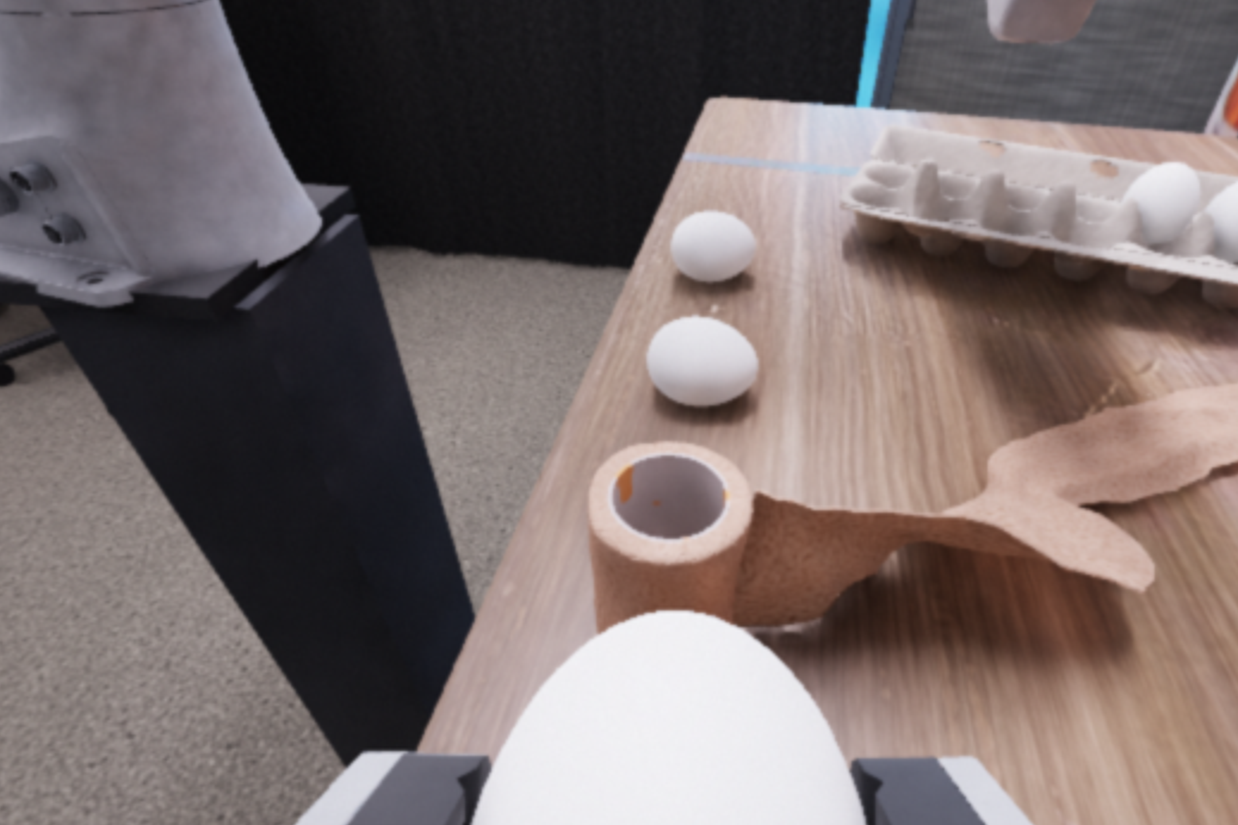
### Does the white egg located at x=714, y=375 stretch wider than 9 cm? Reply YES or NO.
NO

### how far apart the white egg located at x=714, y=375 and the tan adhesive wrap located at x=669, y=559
about 15.6 cm

